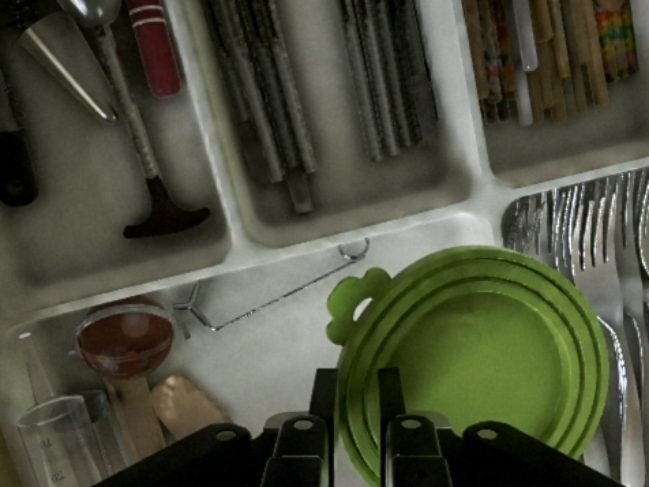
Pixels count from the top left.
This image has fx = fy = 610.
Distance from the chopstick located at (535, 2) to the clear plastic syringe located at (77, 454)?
306 millimetres.

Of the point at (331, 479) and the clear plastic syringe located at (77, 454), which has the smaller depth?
The point at (331, 479).

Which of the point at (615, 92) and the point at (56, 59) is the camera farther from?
The point at (615, 92).

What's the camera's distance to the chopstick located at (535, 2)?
307 millimetres.

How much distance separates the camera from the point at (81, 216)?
313 millimetres.

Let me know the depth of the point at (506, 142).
329 millimetres.

